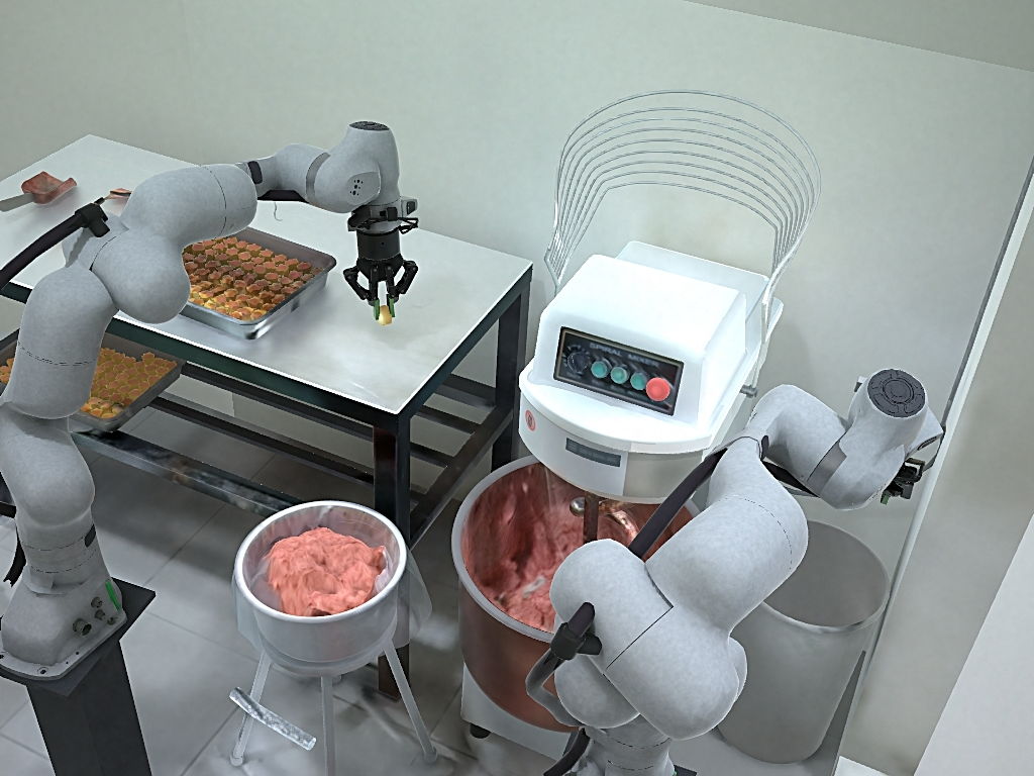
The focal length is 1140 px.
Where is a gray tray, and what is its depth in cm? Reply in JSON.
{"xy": [232, 326], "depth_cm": 211.5}
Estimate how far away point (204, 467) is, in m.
2.390
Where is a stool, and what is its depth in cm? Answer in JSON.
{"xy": [268, 715], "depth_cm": 214.2}
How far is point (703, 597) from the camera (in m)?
1.127
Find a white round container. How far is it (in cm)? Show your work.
Location: (314, 504)
Endpoints: (235, 576), (405, 547)
Size in pixels = sqrt((405 - 235)**2 + (576 - 547)**2) = 172 px
Physical size ~ 29.9 cm
Distance from the camera = focal length * physical size / size in pixels = 1140 * 29.9 / 172 = 198.2 cm
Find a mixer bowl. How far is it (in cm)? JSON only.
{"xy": [485, 653], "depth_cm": 200.8}
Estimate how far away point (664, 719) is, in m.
1.118
